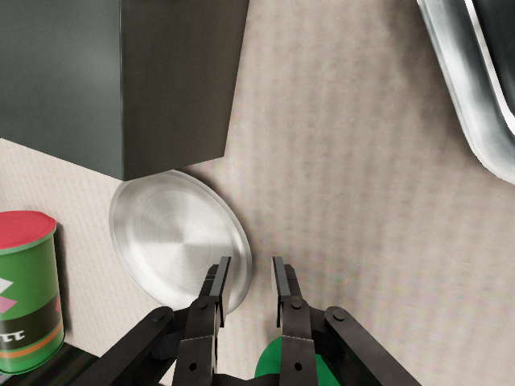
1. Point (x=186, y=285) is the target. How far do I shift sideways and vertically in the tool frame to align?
left: 7 cm and down: 5 cm
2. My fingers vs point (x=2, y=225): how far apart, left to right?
left: 26 cm
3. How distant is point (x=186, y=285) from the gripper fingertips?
roughly 10 cm
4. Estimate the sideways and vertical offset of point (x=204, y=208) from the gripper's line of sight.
left: 4 cm and up: 3 cm
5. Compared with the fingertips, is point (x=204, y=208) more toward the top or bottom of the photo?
top
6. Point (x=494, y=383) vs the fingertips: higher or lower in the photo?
lower
